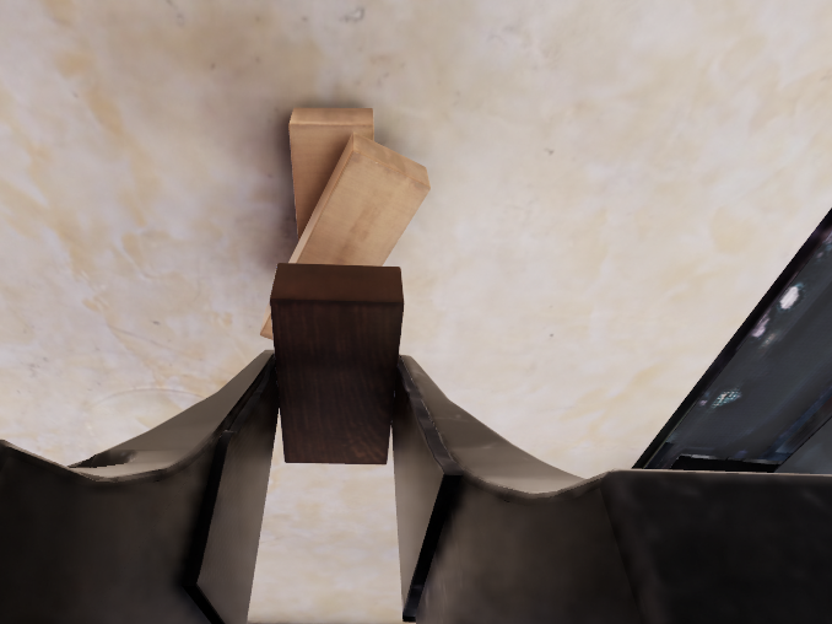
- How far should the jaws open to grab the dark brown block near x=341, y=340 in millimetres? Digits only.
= 30
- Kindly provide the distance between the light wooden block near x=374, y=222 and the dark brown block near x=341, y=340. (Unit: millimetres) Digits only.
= 50
